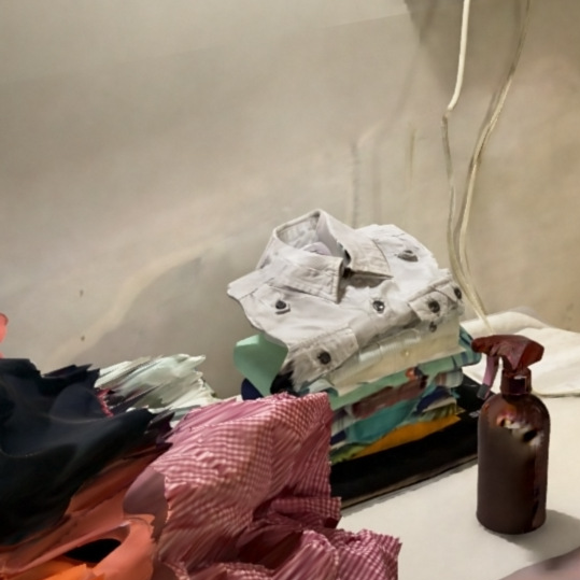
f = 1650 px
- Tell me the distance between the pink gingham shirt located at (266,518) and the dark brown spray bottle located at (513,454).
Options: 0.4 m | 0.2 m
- 0.4 m
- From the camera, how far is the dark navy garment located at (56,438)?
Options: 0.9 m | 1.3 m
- 1.3 m
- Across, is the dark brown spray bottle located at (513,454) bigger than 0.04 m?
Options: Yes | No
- Yes
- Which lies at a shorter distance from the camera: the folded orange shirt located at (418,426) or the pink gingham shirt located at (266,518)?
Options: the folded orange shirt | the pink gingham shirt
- the pink gingham shirt
